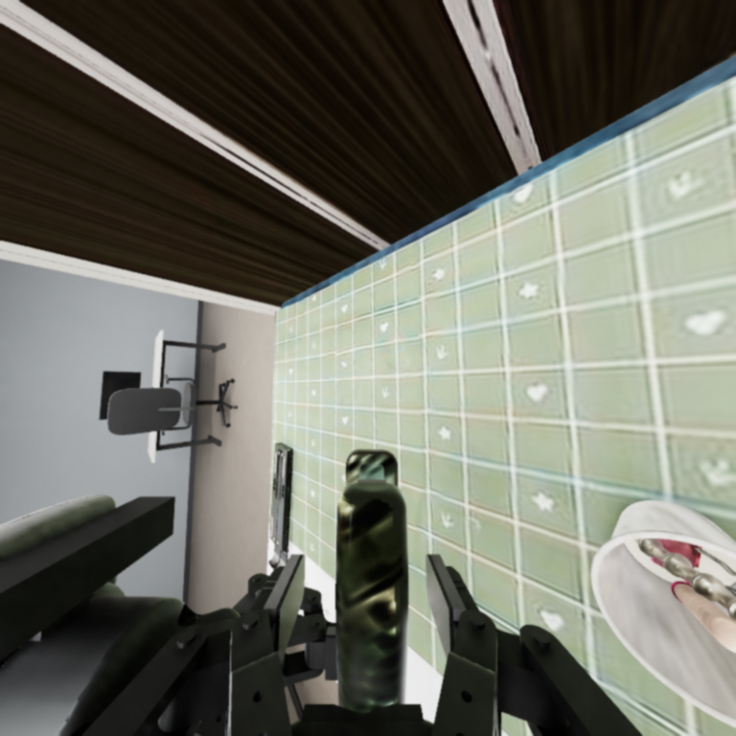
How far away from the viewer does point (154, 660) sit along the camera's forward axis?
74mm

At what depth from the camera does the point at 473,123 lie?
1.729ft

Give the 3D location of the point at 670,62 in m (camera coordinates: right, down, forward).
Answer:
(0.625, -0.631, 0.506)

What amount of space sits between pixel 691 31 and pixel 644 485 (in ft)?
2.93

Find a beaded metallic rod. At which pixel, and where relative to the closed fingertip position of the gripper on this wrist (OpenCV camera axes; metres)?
(706, 584), offset (0.177, 0.004, -0.001)

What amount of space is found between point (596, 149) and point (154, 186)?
886 millimetres

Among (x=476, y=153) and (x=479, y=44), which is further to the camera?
(x=476, y=153)

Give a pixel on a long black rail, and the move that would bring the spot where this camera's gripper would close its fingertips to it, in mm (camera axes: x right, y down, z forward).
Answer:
(286, 473), offset (-176, 121, 403)

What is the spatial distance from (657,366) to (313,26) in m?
0.66

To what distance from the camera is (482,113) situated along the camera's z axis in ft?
1.66

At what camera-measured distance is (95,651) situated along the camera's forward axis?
0.362 ft

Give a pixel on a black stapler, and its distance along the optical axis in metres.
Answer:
[358,651], 0.092 metres

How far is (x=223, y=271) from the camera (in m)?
0.88

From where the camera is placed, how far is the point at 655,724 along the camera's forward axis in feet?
0.56

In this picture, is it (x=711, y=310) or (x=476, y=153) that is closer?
(x=711, y=310)

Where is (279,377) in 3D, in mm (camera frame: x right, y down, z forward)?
(-223, 23, 616)

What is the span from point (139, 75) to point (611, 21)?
2.842ft

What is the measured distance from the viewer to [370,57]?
42.7cm

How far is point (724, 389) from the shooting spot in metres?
0.16
